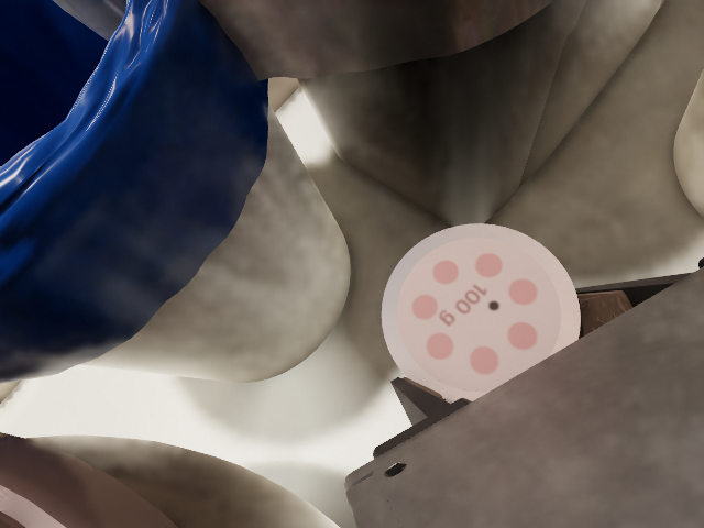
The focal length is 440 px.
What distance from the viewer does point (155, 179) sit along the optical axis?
12.2cm

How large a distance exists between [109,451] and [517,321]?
0.492 ft

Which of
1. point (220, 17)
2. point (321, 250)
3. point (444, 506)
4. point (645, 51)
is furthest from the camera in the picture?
point (645, 51)

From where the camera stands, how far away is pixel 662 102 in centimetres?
31.3

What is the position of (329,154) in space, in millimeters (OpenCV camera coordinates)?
(-19, -93, 377)

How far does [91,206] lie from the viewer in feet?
0.36

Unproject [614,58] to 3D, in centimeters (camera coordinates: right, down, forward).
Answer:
(17.7, -13.9, 30.0)

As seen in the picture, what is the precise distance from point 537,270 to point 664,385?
121 mm

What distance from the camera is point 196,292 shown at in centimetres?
17.6

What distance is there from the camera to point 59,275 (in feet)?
0.38

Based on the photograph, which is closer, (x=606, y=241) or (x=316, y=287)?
(x=316, y=287)

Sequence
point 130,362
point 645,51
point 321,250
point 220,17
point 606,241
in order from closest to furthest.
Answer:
point 220,17, point 130,362, point 321,250, point 606,241, point 645,51

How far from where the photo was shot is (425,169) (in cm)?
27.1

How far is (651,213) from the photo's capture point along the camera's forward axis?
0.29 m

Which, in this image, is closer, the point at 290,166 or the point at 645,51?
the point at 290,166

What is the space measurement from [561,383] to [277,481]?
259mm

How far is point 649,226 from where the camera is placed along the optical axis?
287mm

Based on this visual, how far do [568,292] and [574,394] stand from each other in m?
0.11

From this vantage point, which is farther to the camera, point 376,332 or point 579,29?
point 376,332

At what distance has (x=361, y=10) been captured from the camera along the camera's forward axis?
0.12 metres

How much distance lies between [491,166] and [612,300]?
0.12 m

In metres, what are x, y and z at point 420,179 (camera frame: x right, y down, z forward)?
(0.045, -0.055, 0.288)

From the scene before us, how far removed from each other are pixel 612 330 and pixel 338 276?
0.704 ft
